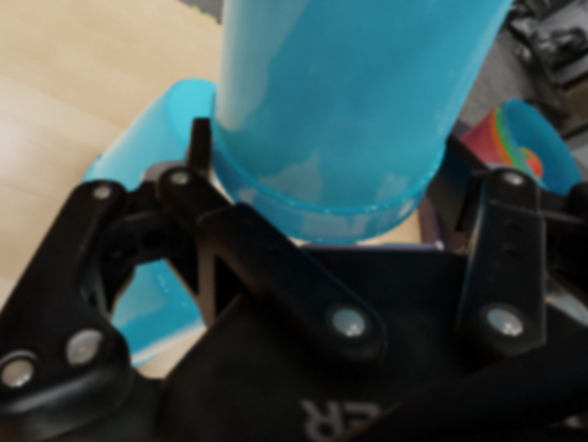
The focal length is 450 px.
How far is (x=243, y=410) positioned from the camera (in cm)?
6.9

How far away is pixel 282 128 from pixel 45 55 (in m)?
0.293

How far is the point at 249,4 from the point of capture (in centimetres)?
8.5

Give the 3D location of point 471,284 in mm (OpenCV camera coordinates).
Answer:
(29, 10, 86)

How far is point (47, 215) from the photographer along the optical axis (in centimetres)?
27.4

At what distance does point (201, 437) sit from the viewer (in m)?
0.066

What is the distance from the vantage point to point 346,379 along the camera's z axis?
0.242 ft

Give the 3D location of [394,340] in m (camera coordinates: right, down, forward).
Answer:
(0.016, 0.018, 0.082)

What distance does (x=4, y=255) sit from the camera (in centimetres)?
25.2

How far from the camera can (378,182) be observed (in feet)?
0.382

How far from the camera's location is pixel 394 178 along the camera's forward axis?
0.385 feet

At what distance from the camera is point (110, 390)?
7.1 centimetres

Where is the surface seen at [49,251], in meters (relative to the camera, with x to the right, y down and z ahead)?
(-0.049, 0.006, 0.086)
